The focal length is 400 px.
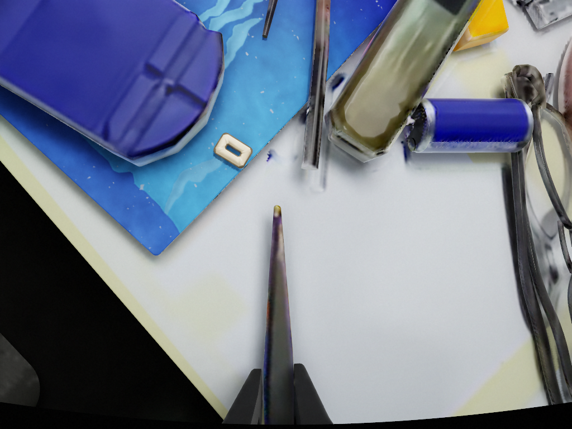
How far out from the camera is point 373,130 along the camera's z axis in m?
0.137

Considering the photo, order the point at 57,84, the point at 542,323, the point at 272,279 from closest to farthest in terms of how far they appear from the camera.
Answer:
1. the point at 57,84
2. the point at 272,279
3. the point at 542,323

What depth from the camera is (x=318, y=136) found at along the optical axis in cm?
13.9

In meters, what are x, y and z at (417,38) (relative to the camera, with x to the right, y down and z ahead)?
(0.046, -0.062, 0.139)

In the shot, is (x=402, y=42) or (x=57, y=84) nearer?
(x=57, y=84)

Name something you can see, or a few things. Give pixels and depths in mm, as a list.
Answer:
- dark grey tweezers [282,360]: 135 mm
- eyeglasses [552,163]: 157 mm
- blue battery [443,133]: 144 mm
- green vape pen [364,111]: 137 mm
- thin rod [321,24]: 140 mm

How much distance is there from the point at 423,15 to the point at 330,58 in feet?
0.113

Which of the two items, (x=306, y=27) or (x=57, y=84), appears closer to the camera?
(x=57, y=84)

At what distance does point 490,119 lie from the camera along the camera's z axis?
0.146 m

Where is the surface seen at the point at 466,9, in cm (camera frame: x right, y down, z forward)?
(6.4, -7.2, 14.0)

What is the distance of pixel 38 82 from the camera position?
11.2cm

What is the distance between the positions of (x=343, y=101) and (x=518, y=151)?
80mm

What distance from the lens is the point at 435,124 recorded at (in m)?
0.142

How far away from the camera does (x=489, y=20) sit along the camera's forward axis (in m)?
0.155

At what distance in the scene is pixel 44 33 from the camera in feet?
0.368

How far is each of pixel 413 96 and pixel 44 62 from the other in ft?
0.380

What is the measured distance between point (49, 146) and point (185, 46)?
0.055 m

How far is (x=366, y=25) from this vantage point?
0.149 m
